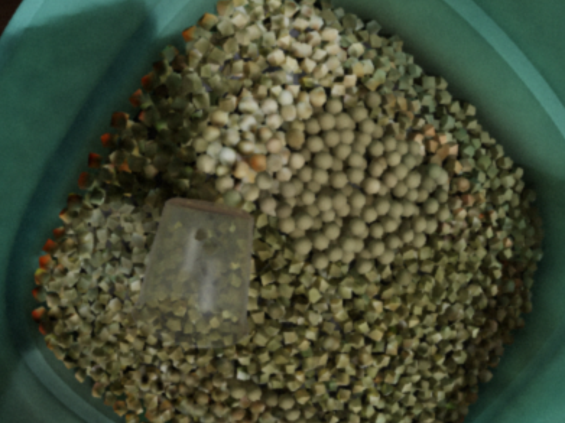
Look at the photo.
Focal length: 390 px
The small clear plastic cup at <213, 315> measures 3.6 cm across.
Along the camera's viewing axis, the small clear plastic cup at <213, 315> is 12.2 cm out.
